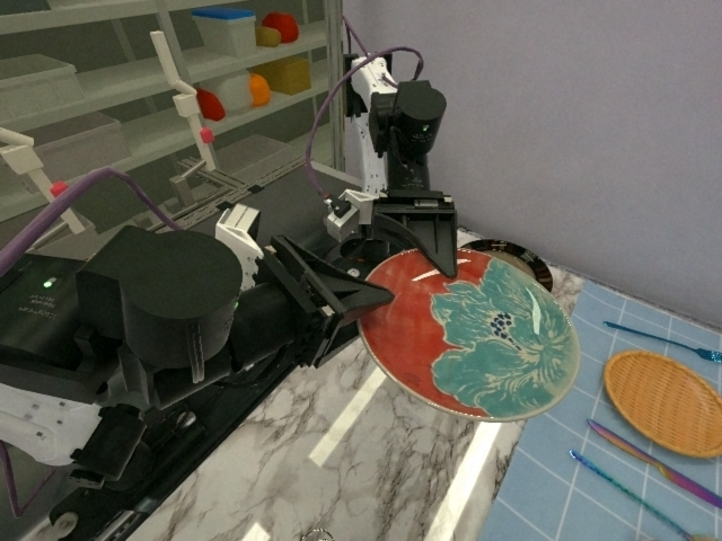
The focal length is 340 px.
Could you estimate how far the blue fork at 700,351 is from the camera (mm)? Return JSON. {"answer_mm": 645}
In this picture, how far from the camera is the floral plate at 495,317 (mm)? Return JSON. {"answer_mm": 360}
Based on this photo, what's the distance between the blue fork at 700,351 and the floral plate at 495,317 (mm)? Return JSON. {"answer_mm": 590}
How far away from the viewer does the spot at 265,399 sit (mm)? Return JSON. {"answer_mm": 592}
